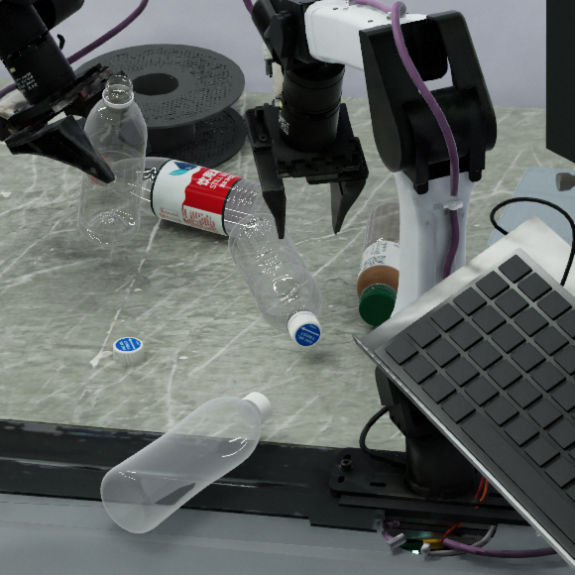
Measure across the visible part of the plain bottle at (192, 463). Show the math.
True span ≈ 6.2 cm
Edges: (168, 430), (208, 484)
Span in pixels = √((208 − 168)² + (484 − 430)²) = 67 px
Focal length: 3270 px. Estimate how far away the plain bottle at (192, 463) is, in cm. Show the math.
Distance = focal length × true span / span in pixels = 3270 × 6.2 / 67 = 302.6 cm
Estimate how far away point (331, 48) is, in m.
2.982
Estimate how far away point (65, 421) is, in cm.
315.4
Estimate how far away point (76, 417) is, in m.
3.159
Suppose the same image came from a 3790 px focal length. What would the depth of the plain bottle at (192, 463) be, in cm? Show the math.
Distance = focal length × true span / span in pixels = 3790 × 6.2 / 67 = 350.7 cm
